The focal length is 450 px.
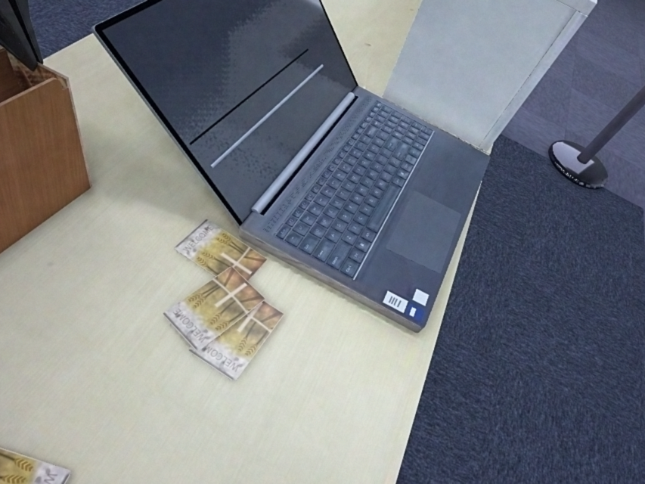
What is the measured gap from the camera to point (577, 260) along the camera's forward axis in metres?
1.776

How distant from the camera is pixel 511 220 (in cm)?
181.5

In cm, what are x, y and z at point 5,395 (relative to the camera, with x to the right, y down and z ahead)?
(-25.4, 12.3, 37.8)

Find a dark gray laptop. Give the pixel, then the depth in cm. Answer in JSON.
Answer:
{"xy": [332, 159], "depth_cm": 61.5}

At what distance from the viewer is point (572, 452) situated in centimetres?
128.8

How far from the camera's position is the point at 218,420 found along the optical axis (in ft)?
1.326

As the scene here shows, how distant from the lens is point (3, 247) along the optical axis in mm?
442

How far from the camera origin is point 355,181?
600mm

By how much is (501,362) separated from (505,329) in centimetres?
12.8

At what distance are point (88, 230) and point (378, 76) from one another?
0.539m

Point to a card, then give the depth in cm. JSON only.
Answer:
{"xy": [227, 345], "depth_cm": 44.2}

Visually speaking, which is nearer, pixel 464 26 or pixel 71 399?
pixel 71 399

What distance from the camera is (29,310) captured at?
420mm

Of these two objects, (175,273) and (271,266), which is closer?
(175,273)

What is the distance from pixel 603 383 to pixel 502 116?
1209 millimetres

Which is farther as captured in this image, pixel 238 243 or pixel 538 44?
pixel 538 44

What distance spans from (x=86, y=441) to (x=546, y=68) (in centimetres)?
68.2

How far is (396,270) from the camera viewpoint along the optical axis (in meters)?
0.530

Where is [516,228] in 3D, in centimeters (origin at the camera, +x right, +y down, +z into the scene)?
(78.3, -5.6, 179.5)
